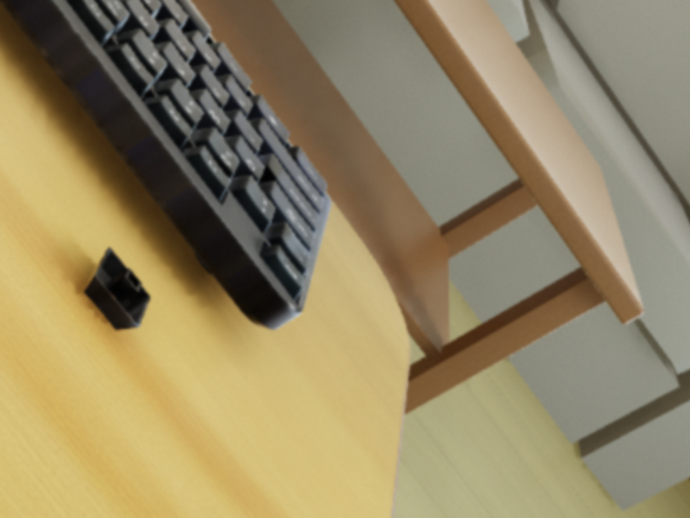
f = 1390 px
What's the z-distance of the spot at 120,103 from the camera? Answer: Maybe 38.8 centimeters.
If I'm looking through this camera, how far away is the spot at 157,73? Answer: Looks like 41.3 centimeters.
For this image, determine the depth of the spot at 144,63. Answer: 41.1 centimeters.
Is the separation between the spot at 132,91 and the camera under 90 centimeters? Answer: Yes
